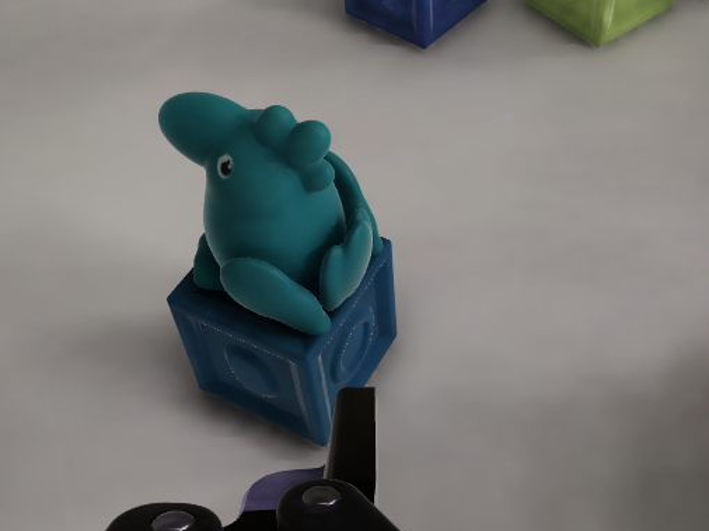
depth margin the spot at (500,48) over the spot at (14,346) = 9.9cm
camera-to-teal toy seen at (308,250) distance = 26.3cm
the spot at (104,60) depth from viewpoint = 46.1cm
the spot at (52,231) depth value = 38.5cm
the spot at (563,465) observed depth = 29.7cm
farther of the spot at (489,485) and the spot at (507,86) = the spot at (507,86)
